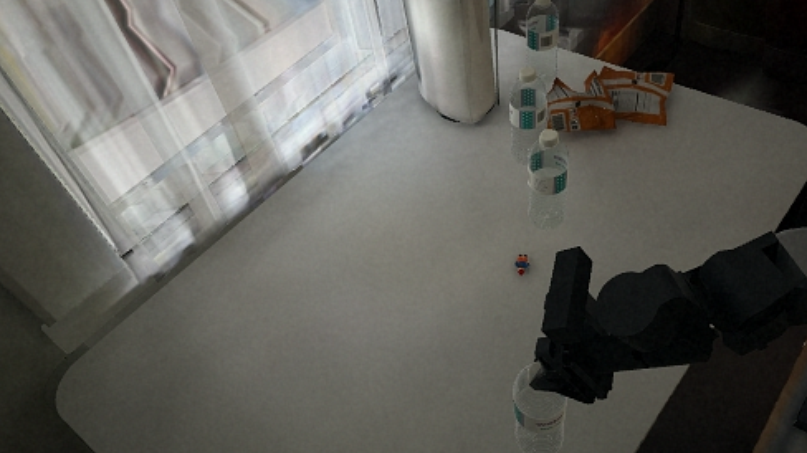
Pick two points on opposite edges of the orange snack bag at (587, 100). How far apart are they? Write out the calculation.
Real size ≈ 12.3 cm
Edge pixels: (547, 104), (611, 98)
Apparent size = sqrt((611 - 547)^2 + (104 - 98)^2) = 64 px
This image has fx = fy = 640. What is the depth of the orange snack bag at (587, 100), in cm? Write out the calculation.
Depth = focal length * real size / apparent size = 640 * 12.3 / 64 = 123.0 cm
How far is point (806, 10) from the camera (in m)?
1.661
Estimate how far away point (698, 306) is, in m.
0.528
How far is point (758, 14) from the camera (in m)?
1.859
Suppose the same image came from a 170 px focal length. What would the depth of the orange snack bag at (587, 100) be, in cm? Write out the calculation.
Depth = focal length * real size / apparent size = 170 * 12.3 / 64 = 32.7 cm
